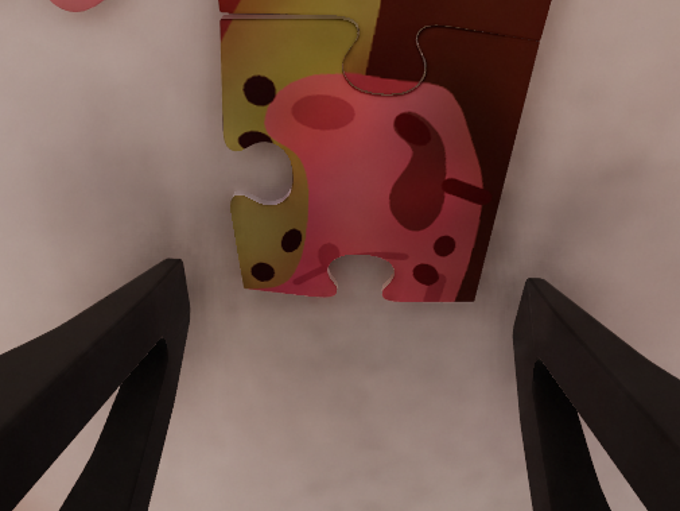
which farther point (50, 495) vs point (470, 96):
point (50, 495)
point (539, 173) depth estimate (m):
0.110
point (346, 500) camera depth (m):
0.177
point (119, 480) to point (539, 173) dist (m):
0.084
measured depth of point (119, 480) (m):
0.098
